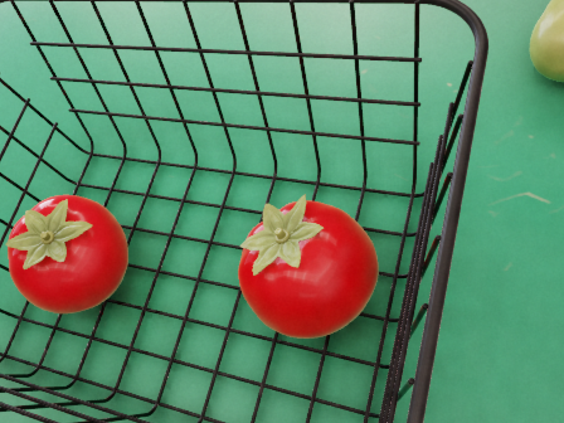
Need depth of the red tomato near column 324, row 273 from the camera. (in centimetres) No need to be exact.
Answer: 28 cm
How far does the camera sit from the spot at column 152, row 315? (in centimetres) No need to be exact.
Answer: 36 cm
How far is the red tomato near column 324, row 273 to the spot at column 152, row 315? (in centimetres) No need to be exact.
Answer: 13 cm
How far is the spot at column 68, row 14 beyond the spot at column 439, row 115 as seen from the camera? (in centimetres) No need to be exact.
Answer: 12 cm
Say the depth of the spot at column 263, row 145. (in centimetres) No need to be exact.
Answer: 39 cm
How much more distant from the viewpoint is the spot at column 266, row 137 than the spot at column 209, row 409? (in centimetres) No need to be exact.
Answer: 7 cm
